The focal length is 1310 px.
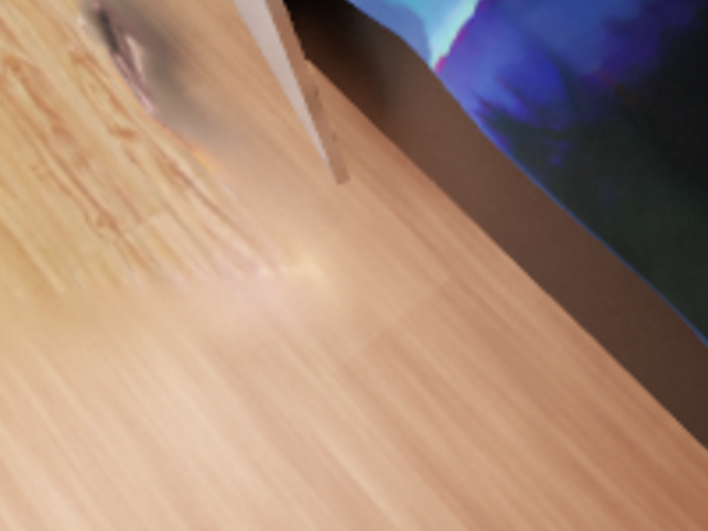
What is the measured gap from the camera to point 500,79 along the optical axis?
0.836m

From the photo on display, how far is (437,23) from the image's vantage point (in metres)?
0.873

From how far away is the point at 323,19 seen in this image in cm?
148.0

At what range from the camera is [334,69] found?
62.48 inches

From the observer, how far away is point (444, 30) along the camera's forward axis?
2.851ft

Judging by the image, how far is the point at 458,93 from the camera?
2.873 ft

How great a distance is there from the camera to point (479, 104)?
859mm

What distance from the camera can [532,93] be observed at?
0.818 meters

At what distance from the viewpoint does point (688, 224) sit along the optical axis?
75.0 centimetres
